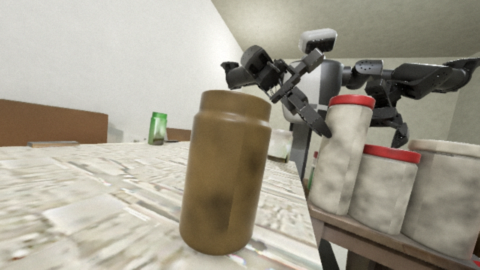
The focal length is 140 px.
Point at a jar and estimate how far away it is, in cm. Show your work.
Position in the image: (352, 112)
Edge pixels: (326, 211), (354, 94)
Size in pixels = √((354 - 326)² + (211 - 94)²) = 120 px
Actual size ≈ 26.6 cm
Depth = focal length × actual size / size in pixels = 140 × 26.6 / 120 = 31.0 cm
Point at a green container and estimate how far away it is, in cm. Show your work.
Position in the image: (157, 124)
Edge pixels: (155, 145), (159, 112)
Size in pixels = √((159 - 155)² + (145 - 112)²) = 33 px
Actual size ≈ 13.2 cm
Depth = focal length × actual size / size in pixels = 140 × 13.2 / 33 = 56.0 cm
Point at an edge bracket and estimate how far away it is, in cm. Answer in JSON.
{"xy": [30, 145], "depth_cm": 32.3}
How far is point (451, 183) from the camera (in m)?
0.247
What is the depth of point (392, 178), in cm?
27.3
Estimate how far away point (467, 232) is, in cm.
23.8
